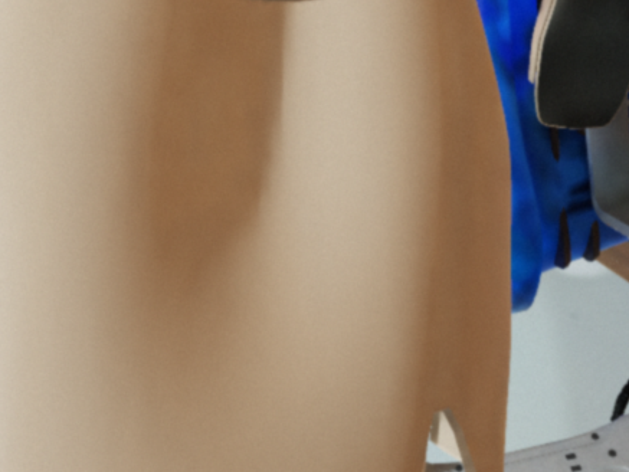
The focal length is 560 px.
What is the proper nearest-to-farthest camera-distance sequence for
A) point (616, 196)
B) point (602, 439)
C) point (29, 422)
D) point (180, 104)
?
point (29, 422) < point (180, 104) < point (602, 439) < point (616, 196)

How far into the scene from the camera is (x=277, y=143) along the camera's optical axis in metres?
0.081

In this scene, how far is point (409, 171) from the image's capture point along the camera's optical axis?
2.93 inches

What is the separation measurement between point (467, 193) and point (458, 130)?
10mm

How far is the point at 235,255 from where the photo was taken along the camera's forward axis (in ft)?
0.234

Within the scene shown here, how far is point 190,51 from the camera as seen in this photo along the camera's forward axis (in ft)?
0.278

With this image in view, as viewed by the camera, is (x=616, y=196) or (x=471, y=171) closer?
(x=471, y=171)

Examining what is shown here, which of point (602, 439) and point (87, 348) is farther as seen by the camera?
point (602, 439)

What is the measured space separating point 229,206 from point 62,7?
42mm

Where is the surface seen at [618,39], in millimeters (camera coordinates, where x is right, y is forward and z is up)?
(214, 380, 139)

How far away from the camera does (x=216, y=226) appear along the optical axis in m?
0.073

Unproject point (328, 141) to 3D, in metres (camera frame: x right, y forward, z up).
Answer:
(0.002, 0.079, 0.013)

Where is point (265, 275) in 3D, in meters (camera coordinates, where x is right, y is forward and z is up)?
(-0.006, 0.070, -0.005)

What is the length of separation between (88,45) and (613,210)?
47.9cm

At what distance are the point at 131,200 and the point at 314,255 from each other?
2.4 centimetres

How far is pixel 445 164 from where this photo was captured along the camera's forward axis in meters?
0.076

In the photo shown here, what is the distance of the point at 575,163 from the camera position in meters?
0.497

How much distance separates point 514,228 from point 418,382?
17.63 inches

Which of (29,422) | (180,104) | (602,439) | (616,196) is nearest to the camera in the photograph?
(29,422)

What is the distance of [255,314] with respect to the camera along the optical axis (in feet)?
0.219

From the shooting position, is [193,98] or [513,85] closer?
[193,98]

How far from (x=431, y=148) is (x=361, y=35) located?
2.3 cm

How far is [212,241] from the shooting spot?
7.2 centimetres
